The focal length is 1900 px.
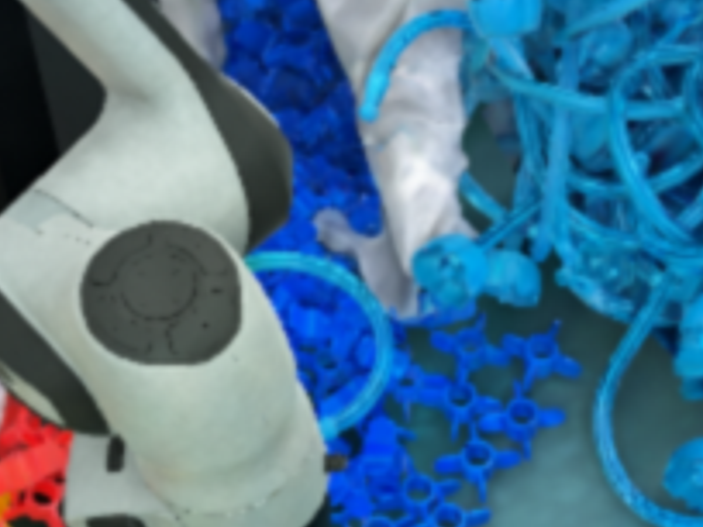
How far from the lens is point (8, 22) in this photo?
164.1 centimetres

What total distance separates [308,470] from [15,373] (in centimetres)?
14.7

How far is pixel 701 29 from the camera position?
4.042 feet

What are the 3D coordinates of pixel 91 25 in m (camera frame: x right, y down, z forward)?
(-0.117, -0.107, 0.854)

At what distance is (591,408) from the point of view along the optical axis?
1252 mm

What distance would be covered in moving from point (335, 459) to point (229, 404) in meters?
0.124

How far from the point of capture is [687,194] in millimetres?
1231

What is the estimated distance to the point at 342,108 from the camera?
4.269 feet

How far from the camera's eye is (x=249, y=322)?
31.92 inches

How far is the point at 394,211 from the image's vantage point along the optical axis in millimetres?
1219

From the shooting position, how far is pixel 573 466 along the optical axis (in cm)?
122.8

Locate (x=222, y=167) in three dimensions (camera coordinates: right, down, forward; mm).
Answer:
(-61, -45, 895)
